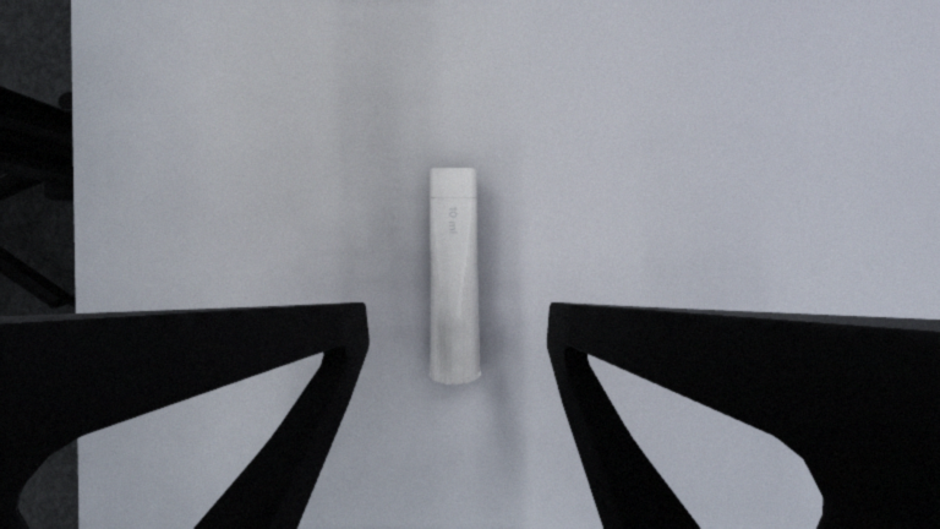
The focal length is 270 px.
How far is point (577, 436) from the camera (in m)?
0.06
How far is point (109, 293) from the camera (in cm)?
13.1
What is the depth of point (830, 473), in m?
0.02
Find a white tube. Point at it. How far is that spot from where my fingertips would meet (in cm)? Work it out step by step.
Where the fingertips would meet: pixel (457, 324), depth ≈ 8.2 cm
White tube: pixel (457, 274), depth ≈ 11.0 cm
Forward = object depth - fingertip depth = 11.0 - 8.2 = 2.8 cm
Right of the fingertips ≈ -0.2 cm
Down from the fingertips ≈ -1.3 cm
Straight-line distance = sqrt(forward^2 + right^2 + down^2) = sqrt(2.8^2 + (-0.2)^2 + (-1.3)^2) = 3.1 cm
